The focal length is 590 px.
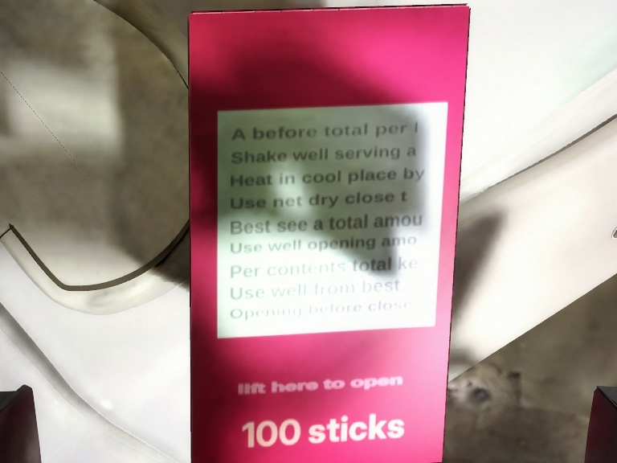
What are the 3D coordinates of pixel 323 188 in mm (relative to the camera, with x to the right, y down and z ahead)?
(4, -11, 150)

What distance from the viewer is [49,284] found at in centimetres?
29.0

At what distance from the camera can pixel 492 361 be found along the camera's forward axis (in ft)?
4.19

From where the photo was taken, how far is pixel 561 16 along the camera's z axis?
278mm

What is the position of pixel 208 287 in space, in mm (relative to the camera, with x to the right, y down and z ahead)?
(-26, 14, 152)

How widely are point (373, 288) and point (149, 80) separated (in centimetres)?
17.1

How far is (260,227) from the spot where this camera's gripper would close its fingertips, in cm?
5.8

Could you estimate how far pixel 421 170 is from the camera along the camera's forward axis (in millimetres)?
151

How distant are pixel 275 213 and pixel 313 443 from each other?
0.06 m

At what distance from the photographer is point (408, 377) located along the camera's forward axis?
159 millimetres

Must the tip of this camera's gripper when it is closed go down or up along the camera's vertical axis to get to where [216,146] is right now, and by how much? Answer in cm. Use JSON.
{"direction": "up", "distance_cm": 5.2}

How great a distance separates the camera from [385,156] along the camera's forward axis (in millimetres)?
150

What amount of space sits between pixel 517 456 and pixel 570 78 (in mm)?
1226

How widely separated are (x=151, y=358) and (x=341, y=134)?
0.20 m

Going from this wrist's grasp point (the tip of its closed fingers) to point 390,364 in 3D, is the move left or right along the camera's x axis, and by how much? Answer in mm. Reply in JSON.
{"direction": "right", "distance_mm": 21}

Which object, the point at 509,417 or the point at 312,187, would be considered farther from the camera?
the point at 509,417

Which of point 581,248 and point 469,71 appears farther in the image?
point 581,248

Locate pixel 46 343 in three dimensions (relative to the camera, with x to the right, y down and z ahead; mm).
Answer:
(-135, 58, 305)

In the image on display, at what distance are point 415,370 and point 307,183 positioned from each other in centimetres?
5.8

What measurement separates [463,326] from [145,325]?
0.19 meters

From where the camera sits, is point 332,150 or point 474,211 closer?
point 332,150

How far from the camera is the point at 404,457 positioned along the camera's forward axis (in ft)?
0.53

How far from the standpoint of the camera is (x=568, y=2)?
0.28 m

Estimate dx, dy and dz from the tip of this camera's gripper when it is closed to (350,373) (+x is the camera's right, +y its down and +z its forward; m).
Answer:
(0.011, 0.007, 0.054)

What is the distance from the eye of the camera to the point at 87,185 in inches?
10.98

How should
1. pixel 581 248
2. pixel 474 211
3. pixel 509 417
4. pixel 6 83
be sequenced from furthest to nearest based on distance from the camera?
1. pixel 509 417
2. pixel 581 248
3. pixel 474 211
4. pixel 6 83

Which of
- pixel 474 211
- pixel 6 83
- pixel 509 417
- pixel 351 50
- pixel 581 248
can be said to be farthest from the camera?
pixel 509 417
